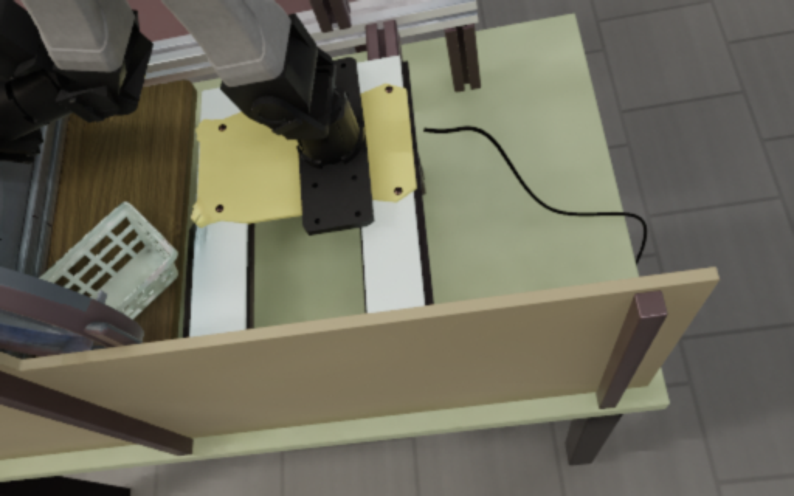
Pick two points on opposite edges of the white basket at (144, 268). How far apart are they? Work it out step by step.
Actual size ~ 10.5 cm
Edges: (82, 237), (147, 306)
Apparent size = sqrt((147 - 82)**2 + (306 - 237)**2) = 95 px
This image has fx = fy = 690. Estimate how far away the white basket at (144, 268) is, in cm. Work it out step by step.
Distance = focal length * actual size / apparent size = 690 * 10.5 / 95 = 76.3 cm
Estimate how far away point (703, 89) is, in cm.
177.0
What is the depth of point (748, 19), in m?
1.83
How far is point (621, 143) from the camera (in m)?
1.75
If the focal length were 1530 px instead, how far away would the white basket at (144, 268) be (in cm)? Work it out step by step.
Distance = focal length * actual size / apparent size = 1530 * 10.5 / 95 = 169.1 cm
